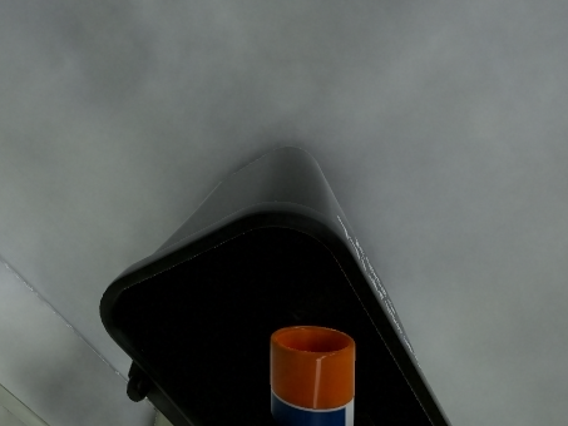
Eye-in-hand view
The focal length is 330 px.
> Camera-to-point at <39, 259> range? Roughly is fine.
approx. 0.35m
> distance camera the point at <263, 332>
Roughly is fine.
approx. 0.27m
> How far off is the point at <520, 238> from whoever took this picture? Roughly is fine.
approx. 0.29m
